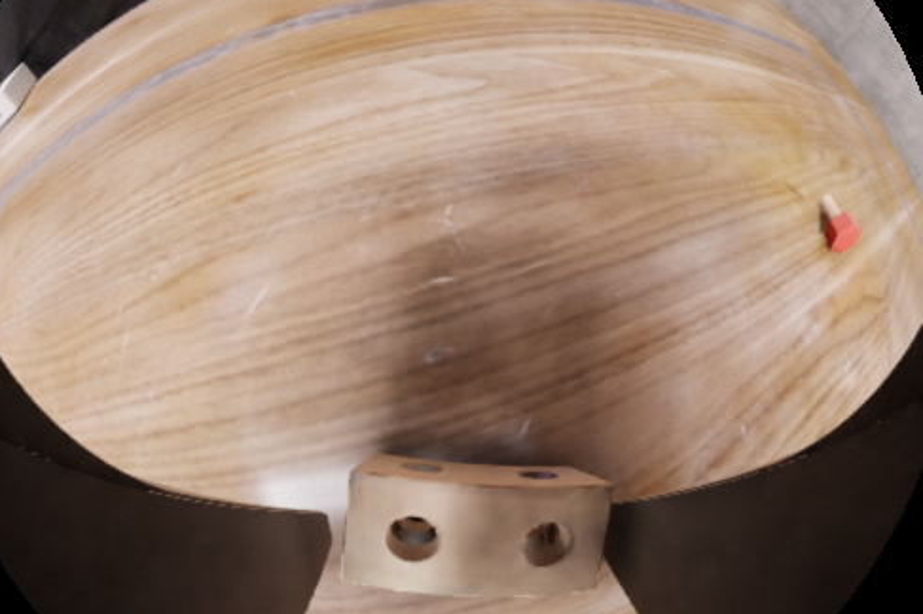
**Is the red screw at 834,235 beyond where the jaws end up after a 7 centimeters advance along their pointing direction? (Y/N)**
N

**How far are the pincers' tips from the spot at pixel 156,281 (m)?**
0.145 meters

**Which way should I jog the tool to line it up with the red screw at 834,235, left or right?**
right

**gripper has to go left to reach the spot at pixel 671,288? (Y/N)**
N

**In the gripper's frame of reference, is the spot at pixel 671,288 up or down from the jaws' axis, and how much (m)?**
up by 0.059 meters

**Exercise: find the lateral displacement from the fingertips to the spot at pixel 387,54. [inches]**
left by 1.3 inches

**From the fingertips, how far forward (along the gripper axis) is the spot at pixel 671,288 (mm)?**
44 millimeters

